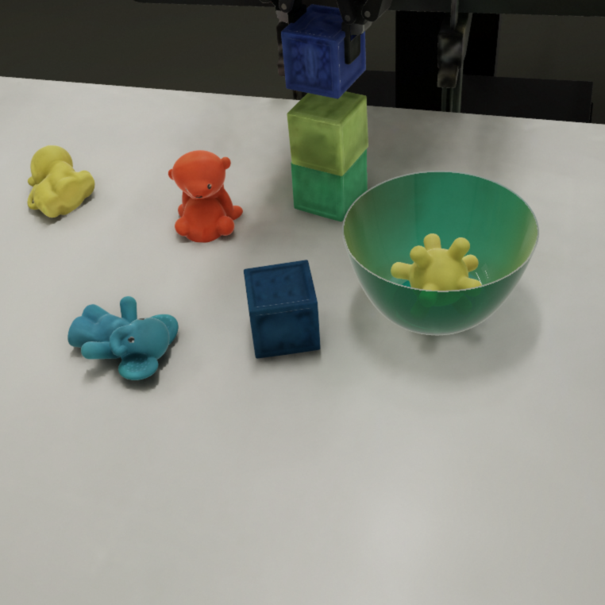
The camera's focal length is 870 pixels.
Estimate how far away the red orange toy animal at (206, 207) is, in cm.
82.3
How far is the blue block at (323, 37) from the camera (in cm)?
76.4
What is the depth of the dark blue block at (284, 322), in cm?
71.7
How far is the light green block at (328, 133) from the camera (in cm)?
83.7
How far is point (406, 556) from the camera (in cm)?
57.5
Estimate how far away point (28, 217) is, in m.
0.901
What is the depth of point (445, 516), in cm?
59.3
